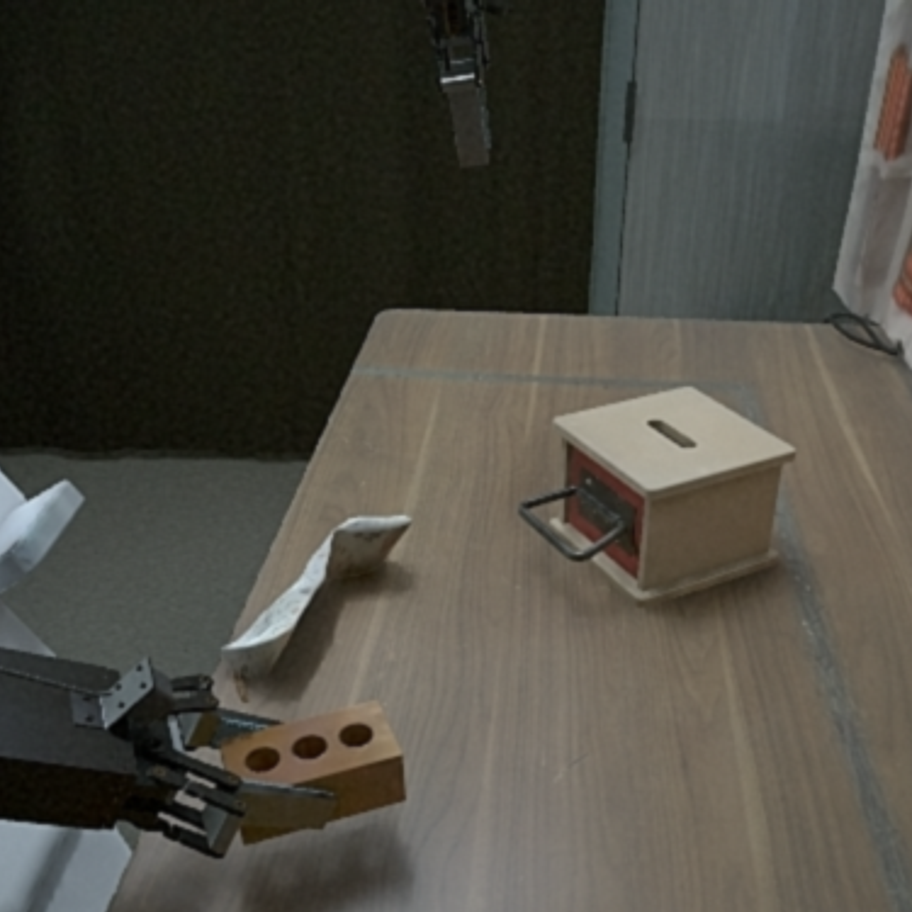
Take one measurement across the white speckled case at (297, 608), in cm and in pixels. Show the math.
True span ≈ 18.2 cm
Edge pixels: (233, 675), (385, 518)
Span in the image = sqrt((385 - 233)^2 + (675 - 518)^2) = 219 px
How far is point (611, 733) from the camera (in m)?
0.818
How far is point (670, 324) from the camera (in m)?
1.494
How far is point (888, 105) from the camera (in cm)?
148.0
